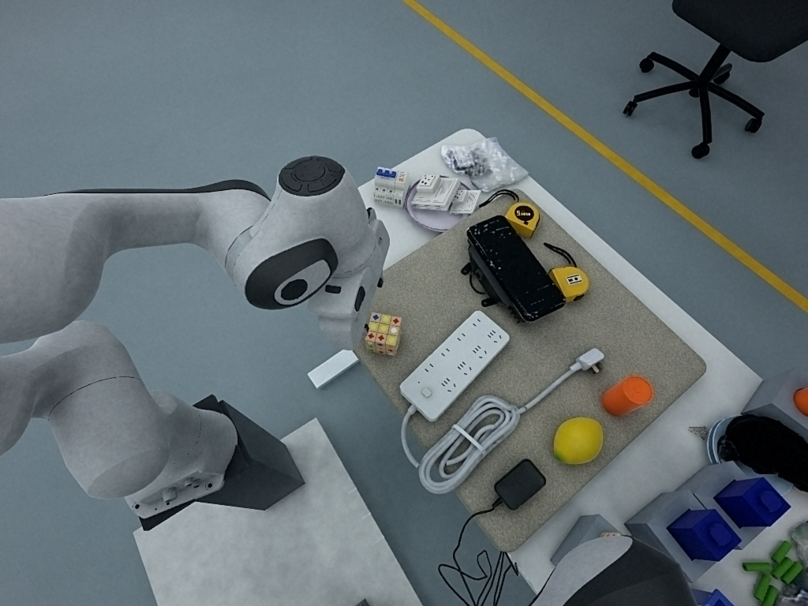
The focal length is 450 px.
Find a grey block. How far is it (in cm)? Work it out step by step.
Pixel: (779, 389)
Opposite edges: (777, 420), (799, 370)
Size in pixels = √((799 − 777)² + (420 − 370)²) = 55 px
Actual size ≈ 10.0 cm
Distance from the camera = focal length × actual size ÷ size in pixels = 450 × 10.0 ÷ 55 = 81.8 cm
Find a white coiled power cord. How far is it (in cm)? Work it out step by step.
Pixel: (473, 458)
Opposite edges: (424, 486), (507, 402)
Size in pixels = √((507 − 424)² + (486 − 402)²) = 118 px
Actual size ≈ 19.8 cm
Distance from the camera = focal length × actual size ÷ size in pixels = 450 × 19.8 ÷ 118 = 75.5 cm
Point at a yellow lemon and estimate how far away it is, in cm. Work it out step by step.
Pixel: (579, 434)
Opposite edges: (578, 417), (578, 463)
Size in pixels = 463 − 417 = 46 px
Actual size ≈ 7.2 cm
Distance from the camera = focal length × actual size ÷ size in pixels = 450 × 7.2 ÷ 46 = 70.4 cm
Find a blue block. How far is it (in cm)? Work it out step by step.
Pixel: (706, 525)
Opposite edges: (684, 512), (723, 557)
Size in pixels = √((723 − 684)² + (557 − 512)²) = 60 px
Actual size ≈ 8.6 cm
Distance from the camera = focal length × actual size ÷ size in pixels = 450 × 8.6 ÷ 60 = 64.5 cm
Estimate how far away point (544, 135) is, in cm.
215.5
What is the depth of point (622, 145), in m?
2.125
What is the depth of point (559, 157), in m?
2.090
